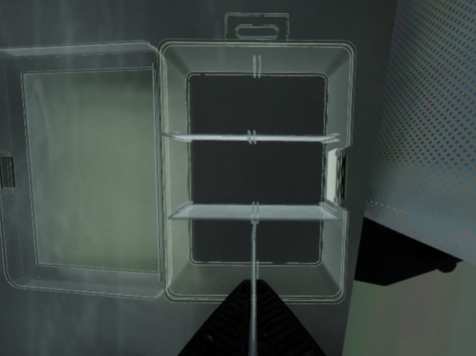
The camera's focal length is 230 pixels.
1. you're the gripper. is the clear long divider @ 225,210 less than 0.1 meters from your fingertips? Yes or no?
Yes.
